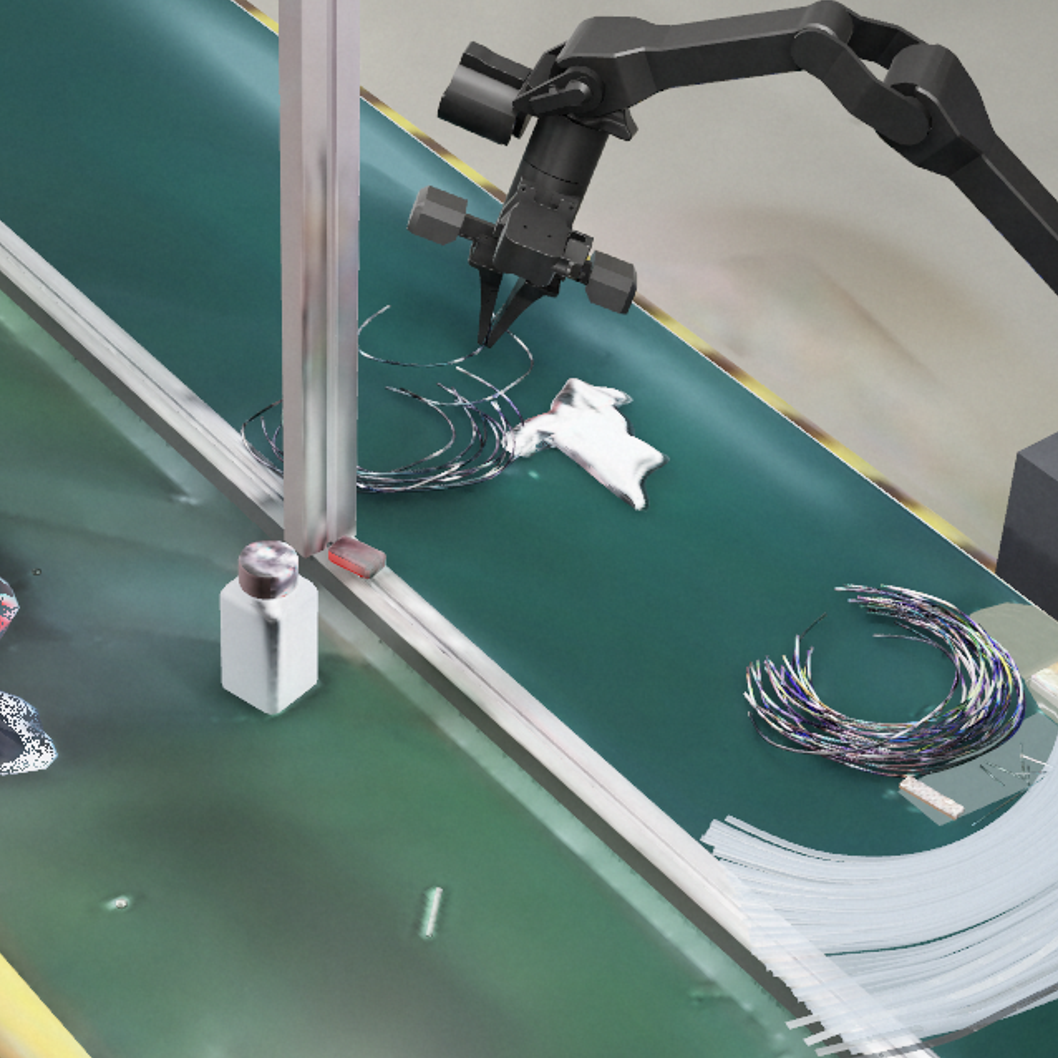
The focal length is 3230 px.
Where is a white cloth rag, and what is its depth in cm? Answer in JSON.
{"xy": [612, 446], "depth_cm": 252.3}
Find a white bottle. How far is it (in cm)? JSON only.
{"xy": [282, 674], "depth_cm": 229.1}
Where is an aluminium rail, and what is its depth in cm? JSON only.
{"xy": [644, 849], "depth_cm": 219.3}
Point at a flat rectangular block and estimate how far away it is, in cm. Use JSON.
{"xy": [1050, 655], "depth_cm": 236.7}
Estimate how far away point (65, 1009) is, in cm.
209.6
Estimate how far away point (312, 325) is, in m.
2.275
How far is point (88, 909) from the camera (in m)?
2.163
